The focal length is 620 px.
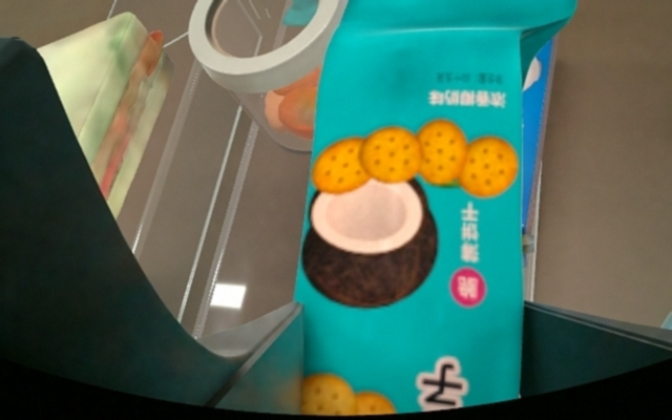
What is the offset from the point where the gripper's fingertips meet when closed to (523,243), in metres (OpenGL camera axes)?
(0.079, 0.007, -0.175)

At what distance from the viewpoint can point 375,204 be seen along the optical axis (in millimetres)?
131

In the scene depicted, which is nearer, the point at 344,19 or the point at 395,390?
the point at 395,390

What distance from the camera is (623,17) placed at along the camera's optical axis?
44.0 cm

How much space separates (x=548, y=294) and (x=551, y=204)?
0.060m

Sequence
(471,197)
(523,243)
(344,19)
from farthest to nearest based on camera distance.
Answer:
(523,243), (344,19), (471,197)

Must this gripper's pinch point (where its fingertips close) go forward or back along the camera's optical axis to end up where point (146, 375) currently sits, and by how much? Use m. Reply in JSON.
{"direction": "back", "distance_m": 0.099}

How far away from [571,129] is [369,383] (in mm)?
340

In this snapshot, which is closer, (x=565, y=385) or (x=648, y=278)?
(x=565, y=385)

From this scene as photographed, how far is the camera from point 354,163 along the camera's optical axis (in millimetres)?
136

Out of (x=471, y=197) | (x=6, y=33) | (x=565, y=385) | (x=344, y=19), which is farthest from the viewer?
(x=6, y=33)

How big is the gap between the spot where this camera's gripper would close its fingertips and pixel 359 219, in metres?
0.023

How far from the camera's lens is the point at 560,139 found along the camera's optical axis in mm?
413

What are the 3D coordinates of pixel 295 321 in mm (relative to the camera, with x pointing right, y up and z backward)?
(-7, -19, -106)

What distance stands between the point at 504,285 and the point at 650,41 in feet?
1.238

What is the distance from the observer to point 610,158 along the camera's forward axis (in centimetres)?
39.7

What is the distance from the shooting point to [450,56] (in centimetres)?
14.0

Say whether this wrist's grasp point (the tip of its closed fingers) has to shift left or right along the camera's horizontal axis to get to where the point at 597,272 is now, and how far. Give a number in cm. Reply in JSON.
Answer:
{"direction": "right", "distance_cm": 14.1}

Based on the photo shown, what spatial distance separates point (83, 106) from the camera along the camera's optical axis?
27.1 centimetres

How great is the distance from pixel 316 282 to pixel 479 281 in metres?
0.033

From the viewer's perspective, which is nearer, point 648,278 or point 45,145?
point 45,145

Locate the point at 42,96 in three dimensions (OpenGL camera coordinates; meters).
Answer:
(-0.011, 0.004, -0.023)

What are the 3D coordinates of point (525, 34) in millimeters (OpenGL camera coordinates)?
(44, 41, -146)

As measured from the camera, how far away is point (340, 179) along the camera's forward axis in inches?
5.36

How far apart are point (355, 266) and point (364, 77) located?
45 mm

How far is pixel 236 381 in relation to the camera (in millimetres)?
57

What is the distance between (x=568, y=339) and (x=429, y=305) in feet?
0.093
